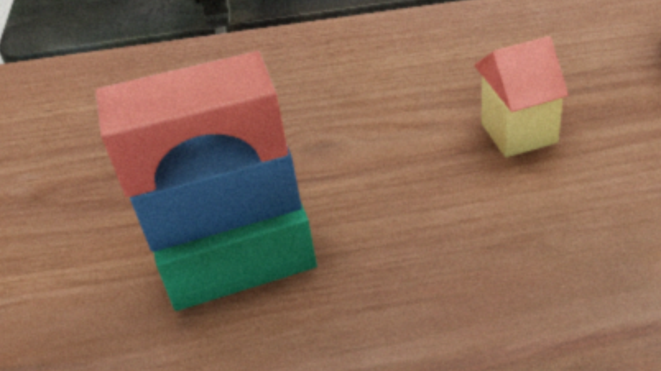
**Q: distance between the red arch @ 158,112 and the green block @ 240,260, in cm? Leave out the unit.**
7.1

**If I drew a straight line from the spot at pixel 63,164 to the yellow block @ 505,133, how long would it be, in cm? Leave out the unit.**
21.5

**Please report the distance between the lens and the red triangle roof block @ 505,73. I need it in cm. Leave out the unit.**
34.8

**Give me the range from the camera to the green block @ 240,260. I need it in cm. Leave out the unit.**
31.7

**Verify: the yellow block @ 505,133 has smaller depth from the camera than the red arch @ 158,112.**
No

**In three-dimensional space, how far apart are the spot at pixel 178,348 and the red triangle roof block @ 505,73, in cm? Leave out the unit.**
18.0

